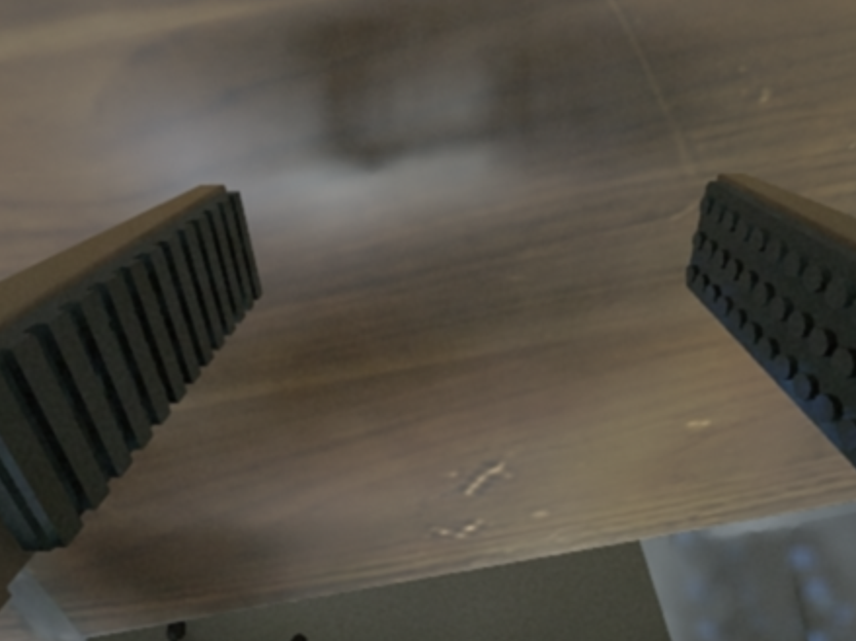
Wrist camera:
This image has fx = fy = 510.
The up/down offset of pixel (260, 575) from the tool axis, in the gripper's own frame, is 166 millimetres down.
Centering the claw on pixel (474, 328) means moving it 4 millimetres to the right and 52 millimetres down.
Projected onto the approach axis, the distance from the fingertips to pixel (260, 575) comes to 36 millimetres.
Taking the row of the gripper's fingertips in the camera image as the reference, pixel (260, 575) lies below it.
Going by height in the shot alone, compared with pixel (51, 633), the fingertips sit higher.
